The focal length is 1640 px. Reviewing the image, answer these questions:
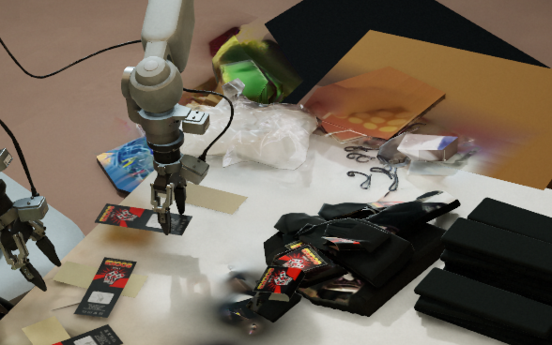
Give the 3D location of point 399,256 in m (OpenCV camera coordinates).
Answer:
(0.225, 0.153, 2.984)

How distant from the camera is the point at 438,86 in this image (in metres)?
3.590

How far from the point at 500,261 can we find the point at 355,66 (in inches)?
34.92

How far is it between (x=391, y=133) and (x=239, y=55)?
136.4cm

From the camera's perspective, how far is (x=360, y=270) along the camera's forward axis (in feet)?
9.673

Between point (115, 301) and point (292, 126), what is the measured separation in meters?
0.604

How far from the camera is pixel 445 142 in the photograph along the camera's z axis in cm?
332.6

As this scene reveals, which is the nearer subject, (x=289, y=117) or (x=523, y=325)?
(x=523, y=325)

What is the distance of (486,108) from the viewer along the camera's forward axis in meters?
3.507

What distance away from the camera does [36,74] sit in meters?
4.761

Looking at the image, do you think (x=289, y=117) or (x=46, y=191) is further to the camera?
(x=46, y=191)

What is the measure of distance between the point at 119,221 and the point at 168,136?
241 mm

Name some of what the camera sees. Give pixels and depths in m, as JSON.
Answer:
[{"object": "cardboard carton", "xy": [516, 99], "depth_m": 3.530}, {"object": "clear plastic bags", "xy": [267, 131], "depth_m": 3.365}, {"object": "sock tag", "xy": [120, 213], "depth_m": 3.139}, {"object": "dotted brown cardboard sheet", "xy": [375, 109], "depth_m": 3.513}, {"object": "small white block", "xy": [425, 144], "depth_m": 3.322}]

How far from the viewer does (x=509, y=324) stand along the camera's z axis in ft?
9.249

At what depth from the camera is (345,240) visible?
2.993m

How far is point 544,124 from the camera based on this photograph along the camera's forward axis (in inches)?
135.56

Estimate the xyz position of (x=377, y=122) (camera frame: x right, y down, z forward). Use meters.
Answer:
(0.215, -0.106, 3.468)

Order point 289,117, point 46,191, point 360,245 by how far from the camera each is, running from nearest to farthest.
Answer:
point 360,245, point 289,117, point 46,191
